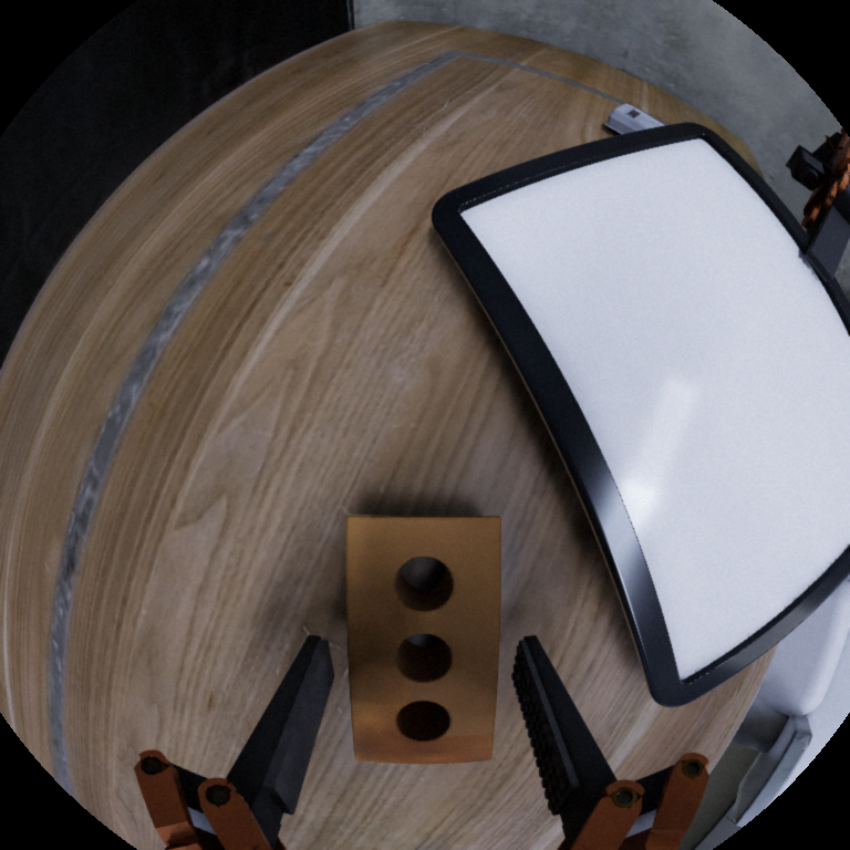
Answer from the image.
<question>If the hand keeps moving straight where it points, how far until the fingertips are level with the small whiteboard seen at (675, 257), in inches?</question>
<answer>1.1 inches</answer>
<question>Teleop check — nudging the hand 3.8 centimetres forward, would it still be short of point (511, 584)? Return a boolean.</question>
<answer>false</answer>
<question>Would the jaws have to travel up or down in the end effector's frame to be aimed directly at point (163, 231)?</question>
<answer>up</answer>
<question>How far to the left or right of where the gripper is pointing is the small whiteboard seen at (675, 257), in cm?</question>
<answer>right 12.2 centimetres</answer>
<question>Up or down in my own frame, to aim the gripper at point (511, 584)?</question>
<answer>up</answer>
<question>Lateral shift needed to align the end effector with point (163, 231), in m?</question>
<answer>left 0.209 metres</answer>
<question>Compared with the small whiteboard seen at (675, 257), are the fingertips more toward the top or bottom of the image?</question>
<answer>bottom</answer>
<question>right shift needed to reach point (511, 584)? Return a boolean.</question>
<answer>true</answer>
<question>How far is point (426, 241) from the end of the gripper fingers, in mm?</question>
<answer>204 millimetres</answer>
